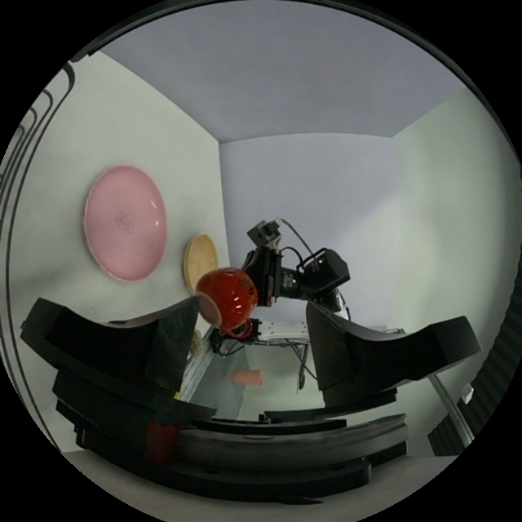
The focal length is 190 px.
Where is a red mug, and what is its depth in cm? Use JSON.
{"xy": [228, 289], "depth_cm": 21.6}
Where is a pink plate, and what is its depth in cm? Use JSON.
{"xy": [124, 229], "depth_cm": 26.8}
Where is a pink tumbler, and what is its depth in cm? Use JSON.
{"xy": [251, 375], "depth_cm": 73.9}
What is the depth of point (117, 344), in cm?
5.4
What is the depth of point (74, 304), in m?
0.165
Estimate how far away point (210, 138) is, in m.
0.634
